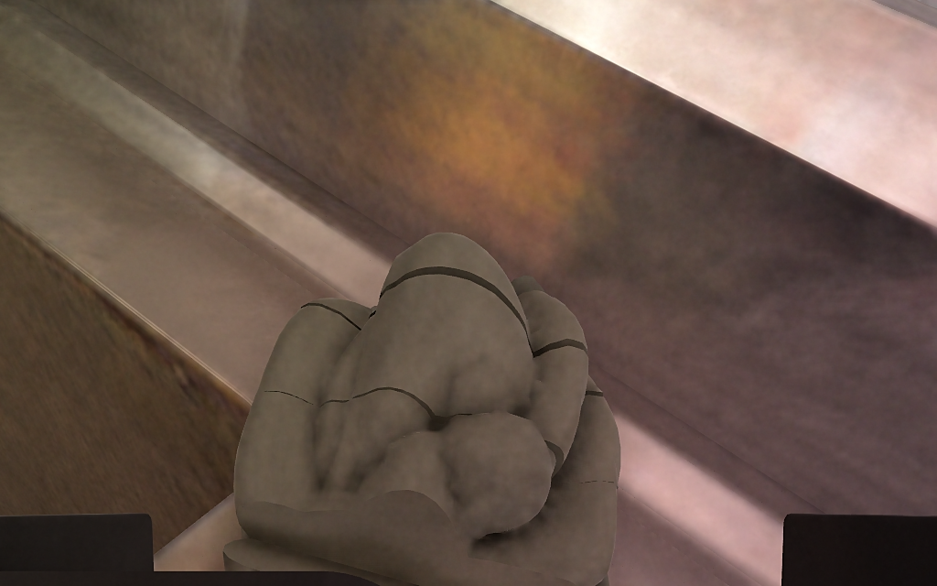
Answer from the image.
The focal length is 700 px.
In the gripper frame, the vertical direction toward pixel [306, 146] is up.
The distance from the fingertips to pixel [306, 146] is 184 millimetres.
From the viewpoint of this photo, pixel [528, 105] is 209 millimetres away.
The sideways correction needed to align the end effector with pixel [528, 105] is 18 millimetres to the right.
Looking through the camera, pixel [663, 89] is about 188 millimetres away.
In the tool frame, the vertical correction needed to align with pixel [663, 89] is 90 millimetres up.
